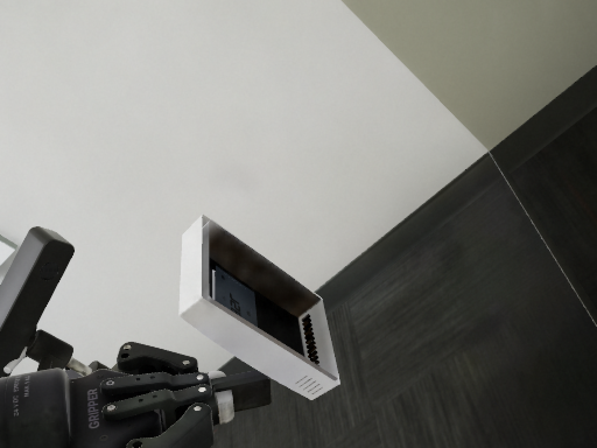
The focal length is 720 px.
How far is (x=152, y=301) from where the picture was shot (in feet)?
7.10

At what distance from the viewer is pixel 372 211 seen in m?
2.05

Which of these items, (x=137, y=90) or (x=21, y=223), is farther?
(x=21, y=223)

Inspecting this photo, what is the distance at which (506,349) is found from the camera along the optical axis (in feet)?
5.50

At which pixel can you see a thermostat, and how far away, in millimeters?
(276,322), 503 millimeters

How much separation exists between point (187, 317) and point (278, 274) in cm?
10.8

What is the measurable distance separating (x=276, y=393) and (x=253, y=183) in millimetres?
696

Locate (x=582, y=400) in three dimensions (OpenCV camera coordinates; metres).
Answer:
(0.579, 0.360, 1.465)

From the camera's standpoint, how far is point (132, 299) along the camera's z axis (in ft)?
7.06

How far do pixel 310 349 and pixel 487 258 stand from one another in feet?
4.85

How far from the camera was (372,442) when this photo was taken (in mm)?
1822

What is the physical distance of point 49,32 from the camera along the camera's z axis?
165.7cm

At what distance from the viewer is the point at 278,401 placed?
7.225 feet

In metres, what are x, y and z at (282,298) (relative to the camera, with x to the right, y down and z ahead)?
(-0.011, 0.053, 0.518)

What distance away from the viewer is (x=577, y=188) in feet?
5.89

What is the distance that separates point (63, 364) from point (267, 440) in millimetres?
1606

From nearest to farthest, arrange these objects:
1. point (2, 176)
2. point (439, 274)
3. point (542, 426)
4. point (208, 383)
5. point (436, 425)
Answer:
point (208, 383) < point (542, 426) < point (436, 425) < point (2, 176) < point (439, 274)
